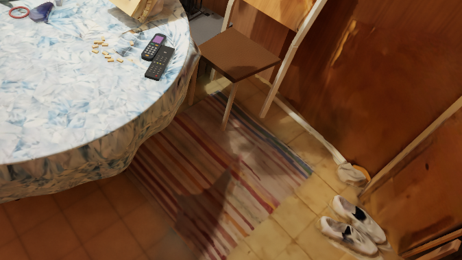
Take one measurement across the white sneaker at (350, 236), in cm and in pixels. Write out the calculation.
Actual span ≈ 29.5 cm
Opposite edges: (318, 219), (377, 250)
Span in pixels = sqrt((377 - 318)^2 + (250 - 219)^2) = 67 px
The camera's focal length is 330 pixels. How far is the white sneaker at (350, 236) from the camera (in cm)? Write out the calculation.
Depth = focal length * actual span / span in pixels = 330 * 29.5 / 67 = 145.3 cm
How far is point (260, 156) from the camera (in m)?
1.806
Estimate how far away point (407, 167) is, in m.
1.411
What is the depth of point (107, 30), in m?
1.162
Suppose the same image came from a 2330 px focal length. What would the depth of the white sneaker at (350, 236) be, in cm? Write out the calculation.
Depth = focal length * actual span / span in pixels = 2330 * 29.5 / 67 = 1025.9 cm
